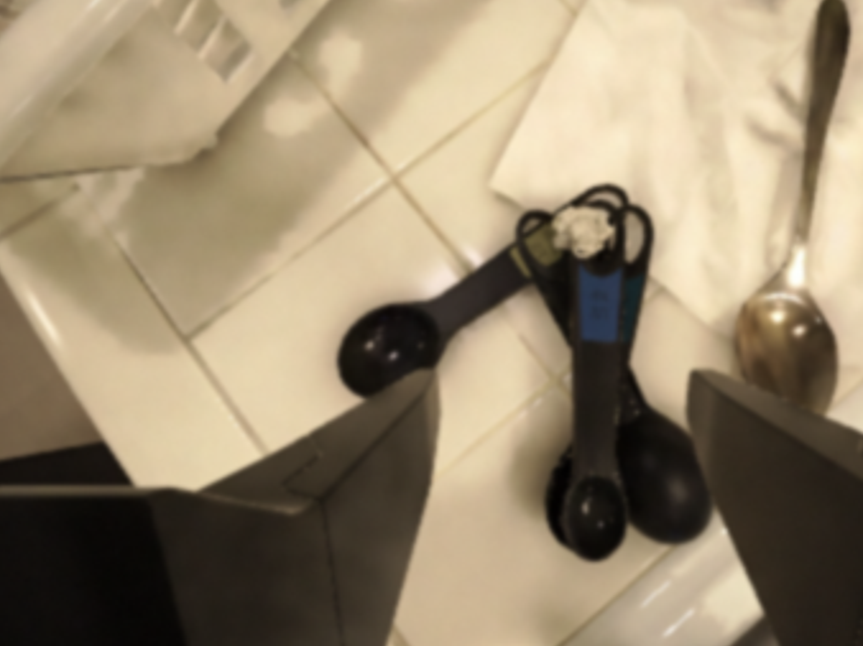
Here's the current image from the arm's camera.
Which is closer to the hand's fingertips, the measuring spoons @ 619,478 or the metal spoon @ 790,325?
the measuring spoons
What's the sideways correction so the jaws line up with the white cloth @ 690,29? A rough figure will do.
7 centimetres to the right
Determine how far the end effector tips are from the point at 243,187. A rough figure will do.
20 centimetres
